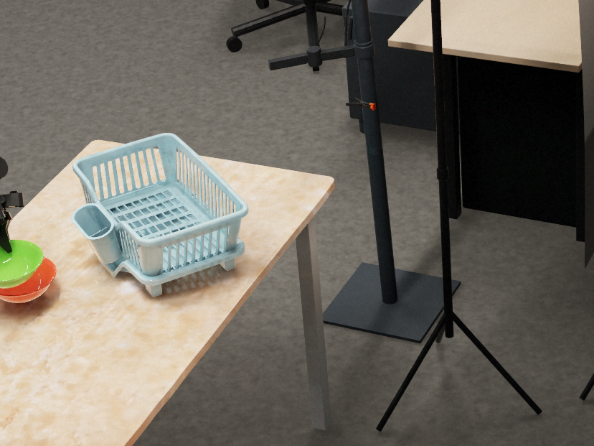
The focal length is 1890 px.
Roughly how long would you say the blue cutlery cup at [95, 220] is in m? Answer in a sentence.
In real life, the blue cutlery cup at [95, 220] is about 0.16 m long.
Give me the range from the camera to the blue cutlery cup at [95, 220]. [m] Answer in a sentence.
Seen from the camera, the blue cutlery cup at [95, 220] lies at a depth of 4.46 m.
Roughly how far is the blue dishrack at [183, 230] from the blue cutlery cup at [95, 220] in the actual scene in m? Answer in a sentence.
Taking depth into account, the blue dishrack at [183, 230] and the blue cutlery cup at [95, 220] are 0.31 m apart.
